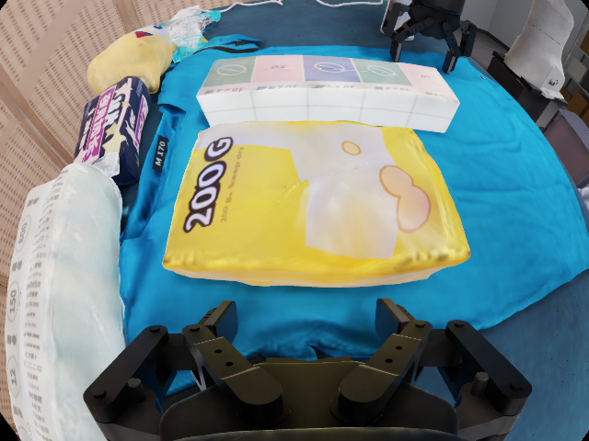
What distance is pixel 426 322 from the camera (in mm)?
96

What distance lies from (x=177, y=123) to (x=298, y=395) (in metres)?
0.30

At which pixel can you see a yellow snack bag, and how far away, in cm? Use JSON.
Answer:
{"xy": [305, 215], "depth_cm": 12.0}

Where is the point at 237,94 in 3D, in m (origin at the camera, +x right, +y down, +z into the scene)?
(-0.054, -0.122, 0.215)

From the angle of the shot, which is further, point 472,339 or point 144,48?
point 144,48

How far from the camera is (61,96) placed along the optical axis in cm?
50.7

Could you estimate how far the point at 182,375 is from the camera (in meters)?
0.14

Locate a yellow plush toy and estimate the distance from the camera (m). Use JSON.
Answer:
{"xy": [109, 69], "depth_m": 0.219}

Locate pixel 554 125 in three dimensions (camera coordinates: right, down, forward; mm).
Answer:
(571, -209, 302)

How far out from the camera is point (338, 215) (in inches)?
4.74

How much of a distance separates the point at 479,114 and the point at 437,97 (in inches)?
5.48

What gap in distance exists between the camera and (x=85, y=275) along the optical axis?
0.422 feet

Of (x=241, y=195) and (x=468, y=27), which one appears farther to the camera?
(x=468, y=27)

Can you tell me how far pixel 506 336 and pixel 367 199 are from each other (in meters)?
0.18

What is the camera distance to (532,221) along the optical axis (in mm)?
186

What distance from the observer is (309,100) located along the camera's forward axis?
0.22 metres

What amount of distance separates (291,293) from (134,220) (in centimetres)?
15.2

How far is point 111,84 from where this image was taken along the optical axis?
233 mm

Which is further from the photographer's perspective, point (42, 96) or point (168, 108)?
point (42, 96)
